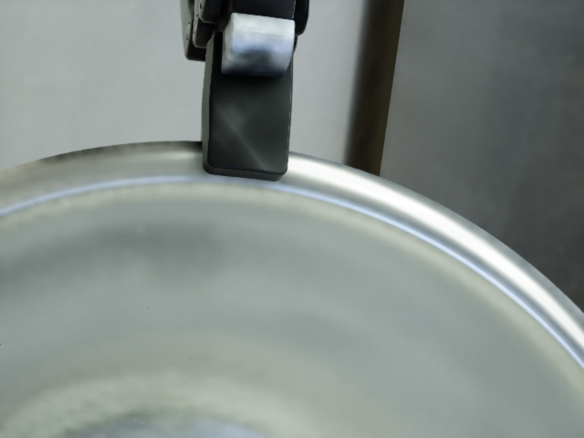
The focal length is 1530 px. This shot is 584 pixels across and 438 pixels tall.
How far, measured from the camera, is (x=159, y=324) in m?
0.45

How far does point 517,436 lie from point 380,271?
0.215ft

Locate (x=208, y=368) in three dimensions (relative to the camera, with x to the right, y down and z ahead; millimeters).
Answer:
(-25, 45, 465)

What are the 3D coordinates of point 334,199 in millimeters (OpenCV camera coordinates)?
(11, -5, 394)

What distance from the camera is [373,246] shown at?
0.40 metres

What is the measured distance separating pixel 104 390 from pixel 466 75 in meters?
0.84

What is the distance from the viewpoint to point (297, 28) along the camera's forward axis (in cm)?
39.7

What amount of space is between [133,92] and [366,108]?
37.2 centimetres

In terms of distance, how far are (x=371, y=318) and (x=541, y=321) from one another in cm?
5.6

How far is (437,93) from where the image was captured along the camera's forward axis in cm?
127.8

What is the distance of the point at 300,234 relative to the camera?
40.6 cm

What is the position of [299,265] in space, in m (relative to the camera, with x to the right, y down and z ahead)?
(0.002, 0.013, 0.424)

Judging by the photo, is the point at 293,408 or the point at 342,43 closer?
the point at 293,408

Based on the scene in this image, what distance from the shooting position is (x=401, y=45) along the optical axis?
1279 mm

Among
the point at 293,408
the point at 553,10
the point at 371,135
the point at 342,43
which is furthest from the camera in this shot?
the point at 371,135

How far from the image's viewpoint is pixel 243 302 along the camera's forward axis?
0.45 meters

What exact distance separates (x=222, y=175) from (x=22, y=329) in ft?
0.28

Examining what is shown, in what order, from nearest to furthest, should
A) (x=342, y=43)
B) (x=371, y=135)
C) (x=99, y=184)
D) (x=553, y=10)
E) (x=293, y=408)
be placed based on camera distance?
1. (x=99, y=184)
2. (x=293, y=408)
3. (x=553, y=10)
4. (x=342, y=43)
5. (x=371, y=135)

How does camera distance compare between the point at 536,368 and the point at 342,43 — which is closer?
the point at 536,368

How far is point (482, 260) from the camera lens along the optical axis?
399 millimetres

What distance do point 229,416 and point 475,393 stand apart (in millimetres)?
81

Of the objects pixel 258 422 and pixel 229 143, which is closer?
pixel 229 143

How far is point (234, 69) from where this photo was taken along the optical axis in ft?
1.28
